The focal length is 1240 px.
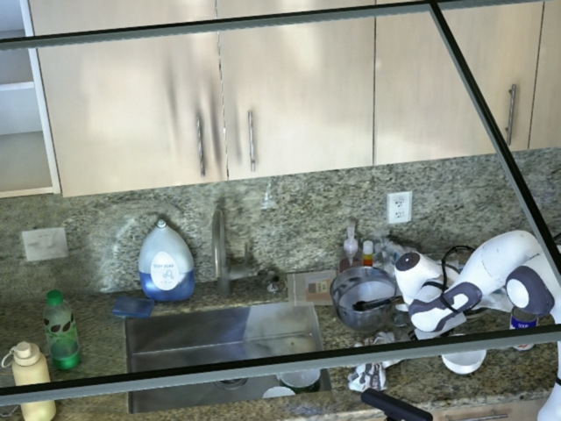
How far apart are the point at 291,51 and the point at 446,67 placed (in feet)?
1.29

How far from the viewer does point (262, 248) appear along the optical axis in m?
3.71

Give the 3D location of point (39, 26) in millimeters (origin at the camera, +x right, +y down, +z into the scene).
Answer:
(-554, -422, 2837)

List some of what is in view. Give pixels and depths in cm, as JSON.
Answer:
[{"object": "yellow water bottle", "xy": [36, 368], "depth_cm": 319.2}, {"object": "metal mixing bowl", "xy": [351, 322], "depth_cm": 348.3}, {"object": "green plastic bottle", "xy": [58, 337], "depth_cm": 339.0}]

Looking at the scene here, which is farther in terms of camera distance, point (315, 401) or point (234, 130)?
point (315, 401)

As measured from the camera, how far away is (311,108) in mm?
3067

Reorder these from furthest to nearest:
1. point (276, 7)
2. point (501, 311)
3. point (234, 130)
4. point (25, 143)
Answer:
point (501, 311)
point (25, 143)
point (234, 130)
point (276, 7)

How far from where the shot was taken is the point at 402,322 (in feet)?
11.75

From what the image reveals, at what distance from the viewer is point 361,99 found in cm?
307.1

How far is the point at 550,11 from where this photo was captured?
2990 millimetres

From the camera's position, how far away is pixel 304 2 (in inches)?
113.69

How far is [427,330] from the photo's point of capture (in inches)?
120.55

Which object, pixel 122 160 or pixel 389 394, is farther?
pixel 389 394

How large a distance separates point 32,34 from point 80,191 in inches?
17.66

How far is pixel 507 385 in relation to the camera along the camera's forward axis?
336.7 cm

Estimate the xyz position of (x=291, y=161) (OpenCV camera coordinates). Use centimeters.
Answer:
(2.8, -12.4, 315.7)

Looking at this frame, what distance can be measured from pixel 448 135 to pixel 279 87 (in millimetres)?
473

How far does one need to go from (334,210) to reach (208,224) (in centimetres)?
37.5
